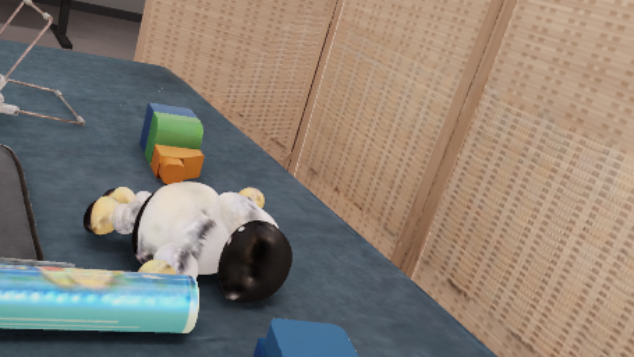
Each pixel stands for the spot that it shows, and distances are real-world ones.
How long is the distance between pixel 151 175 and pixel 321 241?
230mm

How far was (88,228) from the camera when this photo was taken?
56.6 centimetres

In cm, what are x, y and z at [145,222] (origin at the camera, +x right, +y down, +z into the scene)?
(-15.5, 4.0, 55.4)

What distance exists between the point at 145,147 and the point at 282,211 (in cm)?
20.8

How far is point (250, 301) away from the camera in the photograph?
1.858ft

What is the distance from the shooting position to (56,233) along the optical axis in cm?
57.6

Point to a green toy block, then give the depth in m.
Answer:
(184, 128), 0.808 m

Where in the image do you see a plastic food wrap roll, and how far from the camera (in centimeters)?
(160, 303), 46.5 centimeters

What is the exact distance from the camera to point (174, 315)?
0.47m

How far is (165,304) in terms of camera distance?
467 mm

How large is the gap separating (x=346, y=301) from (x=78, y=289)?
0.28 meters

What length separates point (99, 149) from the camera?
0.80m

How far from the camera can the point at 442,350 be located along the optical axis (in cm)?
60.1

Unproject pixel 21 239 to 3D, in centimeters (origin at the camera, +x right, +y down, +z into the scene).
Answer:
(-26.1, 5.4, 53.2)

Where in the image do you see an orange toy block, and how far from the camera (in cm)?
[167, 166], 75.0 cm

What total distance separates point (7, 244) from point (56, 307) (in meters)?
0.12

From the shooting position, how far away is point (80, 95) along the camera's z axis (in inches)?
39.00

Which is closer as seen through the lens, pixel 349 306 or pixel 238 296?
pixel 238 296
